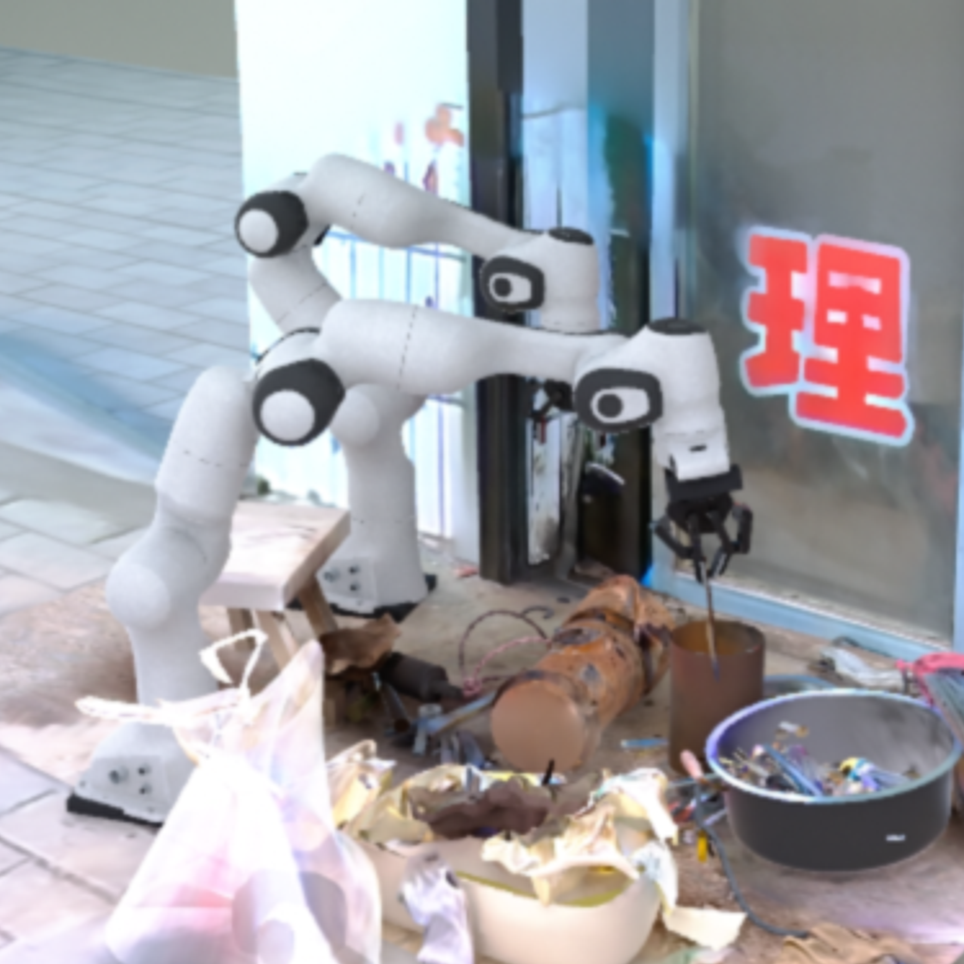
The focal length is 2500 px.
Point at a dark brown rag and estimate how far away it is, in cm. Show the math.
Position in the image: (519, 797)
Edges: (420, 820), (595, 785)
Size in pixels = sqrt((595 - 420)**2 + (820 - 785)**2) = 178 px
Actual size ~ 21.7 cm
Depth = focal length * actual size / size in pixels = 2500 * 21.7 / 178 = 304.8 cm
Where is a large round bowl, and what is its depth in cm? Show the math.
Position in the image: (893, 728)
Edges: (696, 782), (950, 782)
Size in pixels = 950 - 696 = 254 px
Actual size ~ 31.3 cm
Depth = focal length * actual size / size in pixels = 2500 * 31.3 / 254 = 308.1 cm
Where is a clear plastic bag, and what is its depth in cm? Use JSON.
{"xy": [235, 931], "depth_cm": 299.1}
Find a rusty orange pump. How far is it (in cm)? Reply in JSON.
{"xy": [570, 692], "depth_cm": 339.7}
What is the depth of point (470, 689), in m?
3.70
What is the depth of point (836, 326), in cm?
382.7
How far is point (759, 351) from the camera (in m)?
3.96
